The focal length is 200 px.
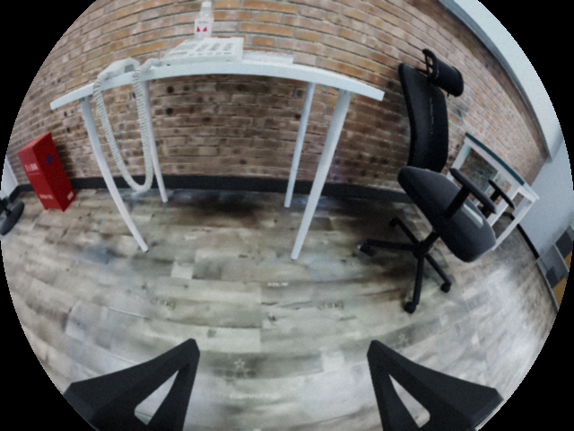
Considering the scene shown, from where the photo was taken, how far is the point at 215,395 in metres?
0.444

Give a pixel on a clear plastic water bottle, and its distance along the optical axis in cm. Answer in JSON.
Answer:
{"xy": [204, 28], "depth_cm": 39.6}

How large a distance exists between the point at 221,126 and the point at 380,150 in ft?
3.049

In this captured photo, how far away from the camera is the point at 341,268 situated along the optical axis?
911 millimetres

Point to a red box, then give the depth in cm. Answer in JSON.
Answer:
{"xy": [65, 198], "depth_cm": 76.8}

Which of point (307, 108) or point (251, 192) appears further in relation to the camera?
point (251, 192)

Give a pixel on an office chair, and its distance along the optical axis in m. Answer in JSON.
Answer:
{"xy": [425, 135], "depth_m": 0.743}

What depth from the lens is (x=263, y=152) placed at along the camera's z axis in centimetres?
103.5

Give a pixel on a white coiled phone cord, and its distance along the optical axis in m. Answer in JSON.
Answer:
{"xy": [149, 63], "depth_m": 0.216}

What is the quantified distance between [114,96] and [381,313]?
173.2cm

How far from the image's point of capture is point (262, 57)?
0.474 m

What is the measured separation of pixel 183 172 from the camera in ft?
3.463

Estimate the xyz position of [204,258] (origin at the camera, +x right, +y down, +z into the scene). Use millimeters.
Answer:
(-374, 192, 828)

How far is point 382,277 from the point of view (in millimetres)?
898

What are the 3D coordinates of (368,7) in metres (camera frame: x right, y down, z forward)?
(0.373, -0.953, 0.490)

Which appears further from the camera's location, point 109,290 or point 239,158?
point 239,158

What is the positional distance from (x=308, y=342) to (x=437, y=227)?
63.7 centimetres

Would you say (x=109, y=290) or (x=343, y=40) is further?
(x=343, y=40)

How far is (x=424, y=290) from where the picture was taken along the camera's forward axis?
86.3 cm

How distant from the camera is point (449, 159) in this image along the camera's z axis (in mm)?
1140

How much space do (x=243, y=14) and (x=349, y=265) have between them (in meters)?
1.269
